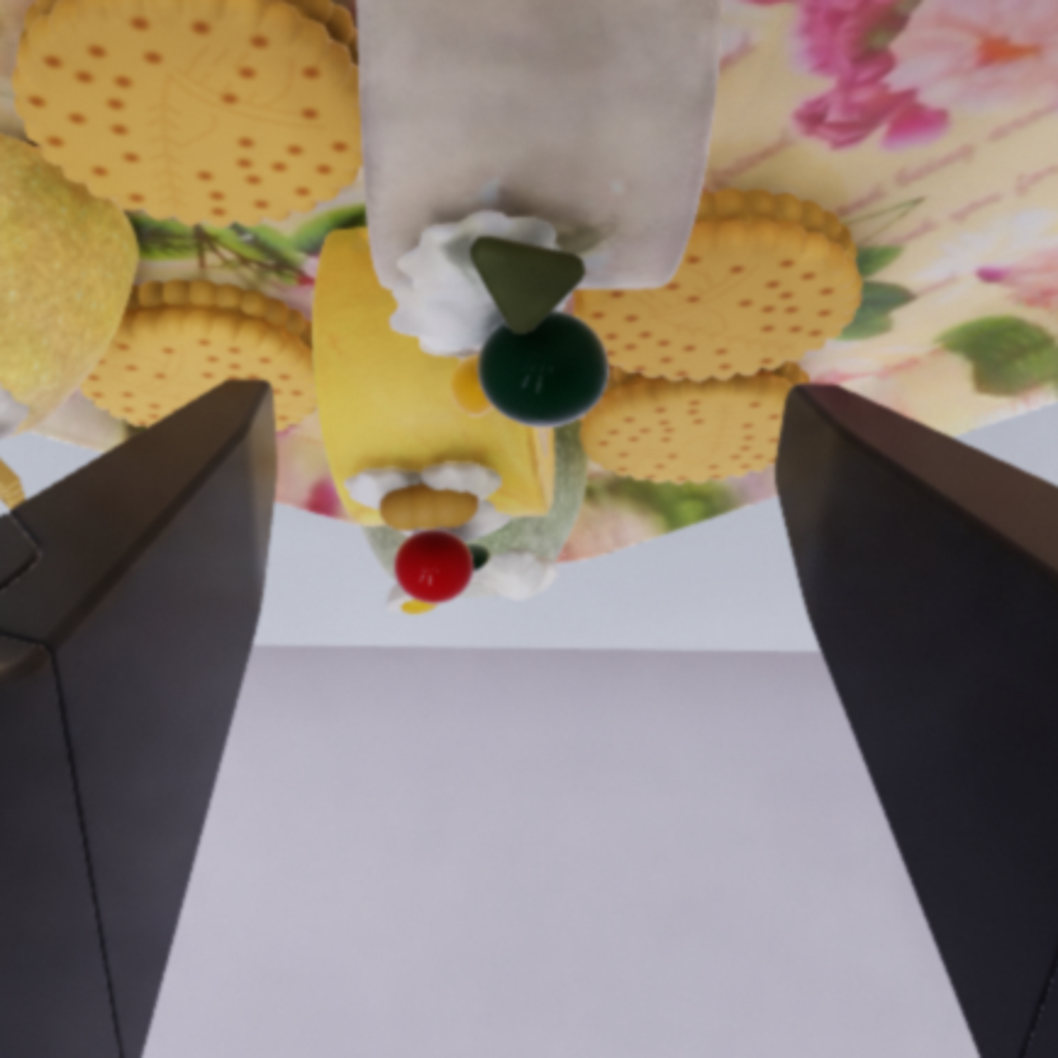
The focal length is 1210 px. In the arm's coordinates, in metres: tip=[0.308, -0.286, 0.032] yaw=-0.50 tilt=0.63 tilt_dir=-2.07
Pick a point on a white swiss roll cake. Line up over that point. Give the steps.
White swiss roll cake: pixel (505, 169)
Spot straight below the gripper: (522, 290)
Error right in the image ~ -0.002 m
Error up in the image ~ 0.006 m
Image right, in the arm's axes = (cos(yaw), sin(yaw)) = (cos(-0.50), sin(-0.50)) = (0.878, -0.479)
Image up, in the arm's axes = (-sin(yaw), cos(yaw)) = (0.479, 0.878)
Move = error right * image right + error up * image up = -0.002 * (0.878, -0.479) + 0.006 * (0.479, 0.878) = (0.001, 0.006) m
Target = tip + move = (0.308, -0.286) + (0.001, 0.006) = (0.309, -0.280) m
Length of the move = sqrt(0.001**2 + 0.006**2) = 0.006 m
Lined up to begin with (within 0.02 m)? 0.006 < 0.02, so yes
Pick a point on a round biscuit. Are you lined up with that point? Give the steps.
Round biscuit: pixel (171, 20)
Spot straight below the gripper: (522, 290)
Error right in the image ~ -0.041 m
Error up in the image ~ -0.008 m (measured in the arm's xy plane; from this camera angle, the point appears above the landing spot)
Image right, in the arm's axes = (cos(yaw), sin(yaw)) = (cos(-0.50), sin(-0.50)) = (0.878, -0.479)
Image up, in the arm's axes = (-sin(yaw), cos(yaw)) = (0.479, 0.878)
Move = error right * image right + error up * image up = -0.041 * (0.878, -0.479) + (-0.008) * (0.479, 0.878) = (-0.040, 0.013) m
Target = tip + move = (0.308, -0.286) + (-0.040, 0.013) = (0.268, -0.273) m
Length of the move = sqrt((-0.040)**2 + 0.013**2) = 0.042 m
Lined up (within 0.02 m)? 0.042 >= 0.02, so no
